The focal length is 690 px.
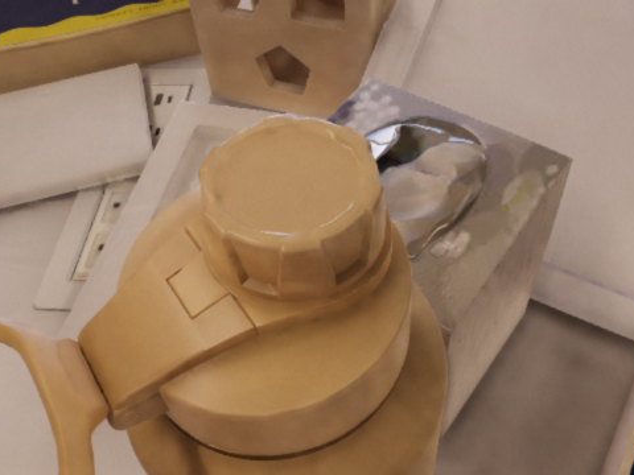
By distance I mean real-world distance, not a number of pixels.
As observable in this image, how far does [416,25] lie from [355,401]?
1.143 ft

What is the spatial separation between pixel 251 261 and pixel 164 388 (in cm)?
3.3

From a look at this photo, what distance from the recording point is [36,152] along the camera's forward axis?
1.680ft

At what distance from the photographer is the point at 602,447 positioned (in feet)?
1.183

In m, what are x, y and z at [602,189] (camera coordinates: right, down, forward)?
(0.164, -0.028, 0.394)

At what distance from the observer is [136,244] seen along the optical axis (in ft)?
0.550

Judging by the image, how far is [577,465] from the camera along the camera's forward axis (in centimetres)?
35.6

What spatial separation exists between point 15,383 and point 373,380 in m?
0.329

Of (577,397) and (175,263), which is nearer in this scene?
(175,263)

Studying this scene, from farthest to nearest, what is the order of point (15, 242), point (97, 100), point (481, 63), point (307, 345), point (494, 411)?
point (97, 100)
point (15, 242)
point (481, 63)
point (494, 411)
point (307, 345)

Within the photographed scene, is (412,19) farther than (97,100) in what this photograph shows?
No

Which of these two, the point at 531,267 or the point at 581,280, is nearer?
the point at 531,267

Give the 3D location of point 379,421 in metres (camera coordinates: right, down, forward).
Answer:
(0.015, 0.044, 0.164)

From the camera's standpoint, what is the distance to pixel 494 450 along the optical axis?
0.364 meters

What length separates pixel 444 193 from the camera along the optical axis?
1.068ft

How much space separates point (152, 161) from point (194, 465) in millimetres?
339

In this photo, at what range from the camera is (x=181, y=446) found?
165mm

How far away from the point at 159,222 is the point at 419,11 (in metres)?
0.328

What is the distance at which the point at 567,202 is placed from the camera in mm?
402

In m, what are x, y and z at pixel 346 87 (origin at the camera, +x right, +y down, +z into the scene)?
(0.021, -0.107, 0.493)

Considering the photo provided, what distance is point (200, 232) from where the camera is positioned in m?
0.159

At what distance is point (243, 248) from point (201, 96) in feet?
1.454

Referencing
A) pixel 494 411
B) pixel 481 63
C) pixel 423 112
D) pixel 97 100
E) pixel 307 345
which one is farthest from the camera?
pixel 97 100
